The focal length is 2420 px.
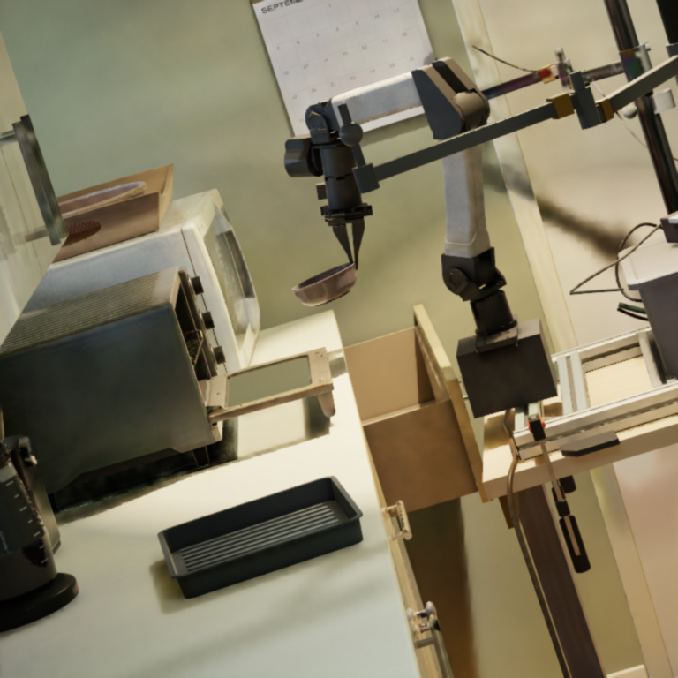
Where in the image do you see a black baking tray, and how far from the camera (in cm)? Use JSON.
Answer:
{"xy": [202, 554], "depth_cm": 310.5}

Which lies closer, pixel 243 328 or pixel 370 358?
pixel 243 328

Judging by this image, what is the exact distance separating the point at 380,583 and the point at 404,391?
2.006 meters

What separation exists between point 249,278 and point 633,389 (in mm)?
842

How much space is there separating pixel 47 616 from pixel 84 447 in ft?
1.994

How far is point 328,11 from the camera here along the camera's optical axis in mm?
4635

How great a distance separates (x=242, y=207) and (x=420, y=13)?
20.01 inches

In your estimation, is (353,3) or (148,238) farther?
(353,3)

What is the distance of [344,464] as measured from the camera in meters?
3.378

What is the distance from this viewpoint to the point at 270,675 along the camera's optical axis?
8.265 ft

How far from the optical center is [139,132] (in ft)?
15.340

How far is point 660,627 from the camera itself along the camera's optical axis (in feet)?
16.052

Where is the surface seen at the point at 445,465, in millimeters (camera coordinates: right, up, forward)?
(175, -208, 3977)

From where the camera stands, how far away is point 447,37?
466.3 centimetres

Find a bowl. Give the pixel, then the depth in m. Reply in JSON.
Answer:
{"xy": [330, 283], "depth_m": 3.988}

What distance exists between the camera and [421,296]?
474.7 centimetres

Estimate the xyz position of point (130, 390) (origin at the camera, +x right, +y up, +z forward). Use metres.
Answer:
(-0.311, -0.077, 3.608)

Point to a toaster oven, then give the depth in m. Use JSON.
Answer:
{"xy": [115, 364], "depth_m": 3.601}

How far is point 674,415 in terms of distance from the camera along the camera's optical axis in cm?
371.7

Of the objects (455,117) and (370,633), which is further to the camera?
(455,117)
